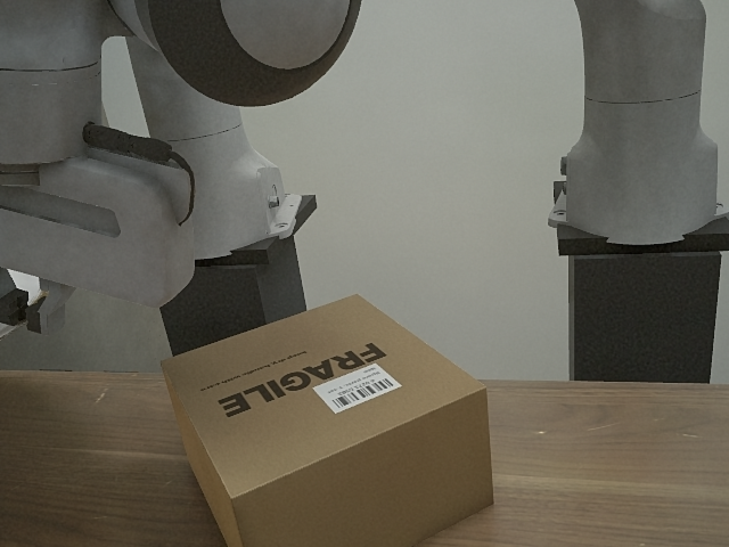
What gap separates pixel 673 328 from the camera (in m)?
0.715

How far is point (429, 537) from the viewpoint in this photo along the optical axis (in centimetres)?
38.5

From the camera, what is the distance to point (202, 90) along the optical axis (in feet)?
1.005

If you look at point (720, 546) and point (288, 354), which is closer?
point (720, 546)

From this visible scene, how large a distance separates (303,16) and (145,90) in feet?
1.731

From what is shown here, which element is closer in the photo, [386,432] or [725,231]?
[386,432]

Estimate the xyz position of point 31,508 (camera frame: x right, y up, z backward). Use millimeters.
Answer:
(-222, -157, -451)

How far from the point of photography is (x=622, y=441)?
0.438m

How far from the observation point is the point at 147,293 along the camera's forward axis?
36.9 cm

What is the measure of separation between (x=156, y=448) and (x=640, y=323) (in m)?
0.505

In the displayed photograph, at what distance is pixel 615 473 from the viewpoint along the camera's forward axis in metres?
0.413

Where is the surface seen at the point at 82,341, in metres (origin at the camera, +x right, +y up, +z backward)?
(-0.563, -0.135, -1.352)

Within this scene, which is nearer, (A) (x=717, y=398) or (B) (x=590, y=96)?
(A) (x=717, y=398)

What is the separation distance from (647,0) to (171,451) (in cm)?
55.6

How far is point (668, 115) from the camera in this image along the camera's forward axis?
0.645 m

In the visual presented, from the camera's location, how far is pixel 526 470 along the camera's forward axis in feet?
1.395

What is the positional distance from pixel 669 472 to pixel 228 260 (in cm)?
55.0
